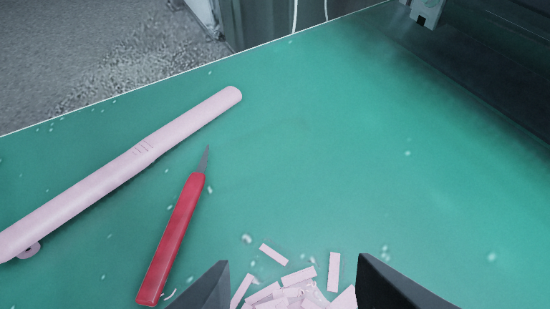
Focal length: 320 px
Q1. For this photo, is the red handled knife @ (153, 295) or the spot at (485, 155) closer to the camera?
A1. The red handled knife @ (153, 295)

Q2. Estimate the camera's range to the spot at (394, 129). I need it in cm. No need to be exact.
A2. 34 cm

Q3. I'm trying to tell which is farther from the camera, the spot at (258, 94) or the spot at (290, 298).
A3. The spot at (258, 94)

